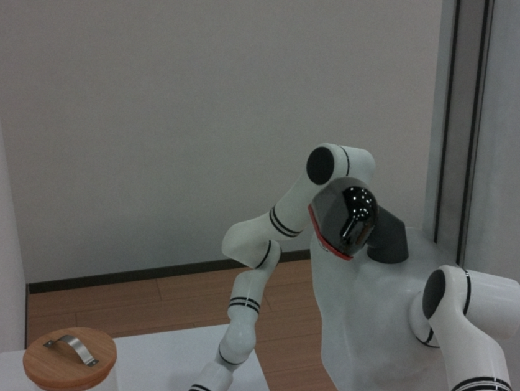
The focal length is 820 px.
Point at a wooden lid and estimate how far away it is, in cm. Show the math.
Position in the image: (64, 350)
Edges: (23, 365), (116, 350)
Apparent size = sqrt((116 - 23)^2 + (365 - 350)^2) = 94 px
Real size: about 15.0 cm
Depth = focal length * real size / apparent size = 820 * 15.0 / 94 = 130.9 cm
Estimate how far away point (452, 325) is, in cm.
98.9
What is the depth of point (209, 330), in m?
1.971
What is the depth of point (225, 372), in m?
1.430
